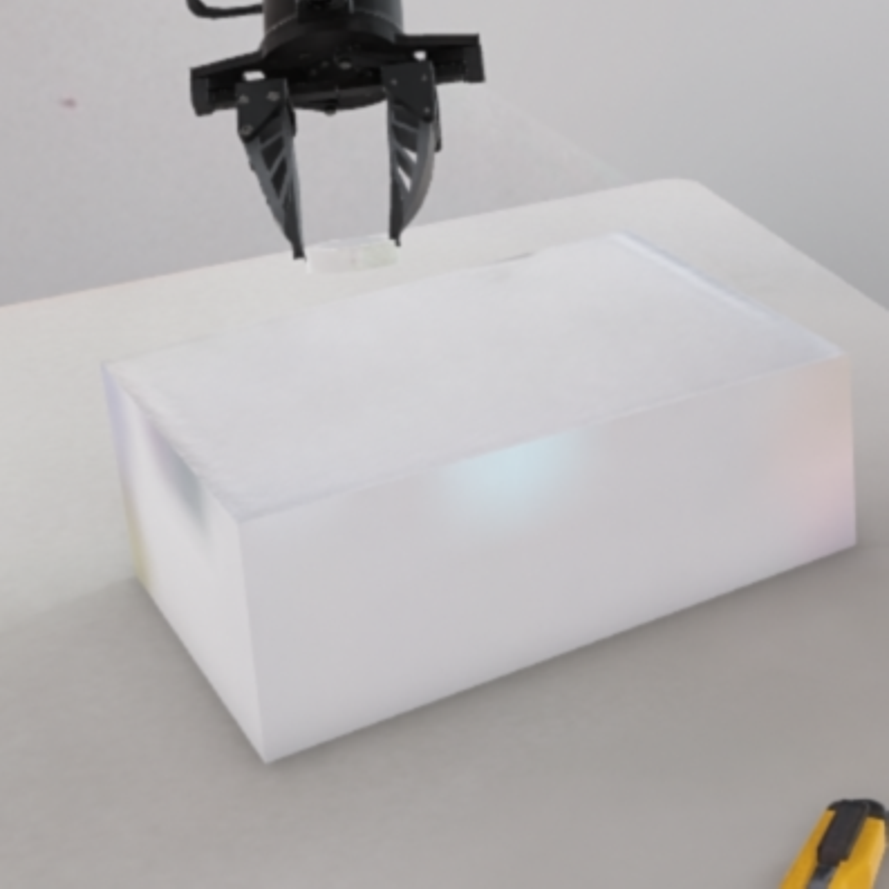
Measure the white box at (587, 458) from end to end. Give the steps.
Actual size: about 39.3 cm
Edge pixels: (137, 573), (850, 392)
Apparent size = sqrt((850 - 137)^2 + (573 - 392)^2) = 736 px
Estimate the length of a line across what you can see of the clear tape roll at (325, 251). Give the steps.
Actual size: about 4.4 cm
Edge pixels: (306, 260), (398, 248)
Apparent size = sqrt((398 - 306)^2 + (260 - 248)^2) = 93 px
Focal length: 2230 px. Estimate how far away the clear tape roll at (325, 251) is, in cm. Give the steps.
Depth = focal length * actual size / apparent size = 2230 * 4.4 / 93 = 105.5 cm
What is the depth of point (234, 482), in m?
1.068
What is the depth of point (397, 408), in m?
1.130
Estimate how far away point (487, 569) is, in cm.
109.2
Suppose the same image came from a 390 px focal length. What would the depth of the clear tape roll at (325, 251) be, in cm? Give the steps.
Depth = focal length * actual size / apparent size = 390 * 4.4 / 93 = 18.5 cm
